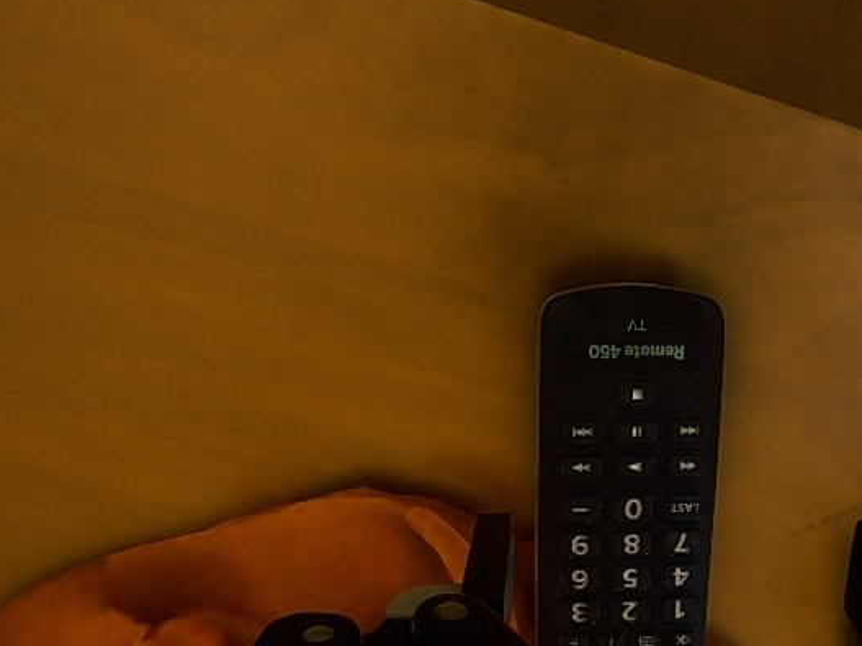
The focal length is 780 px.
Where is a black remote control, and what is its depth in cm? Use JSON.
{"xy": [648, 517], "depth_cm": 21.8}
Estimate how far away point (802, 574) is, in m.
0.261
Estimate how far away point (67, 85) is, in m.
0.198
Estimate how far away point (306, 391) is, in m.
0.235
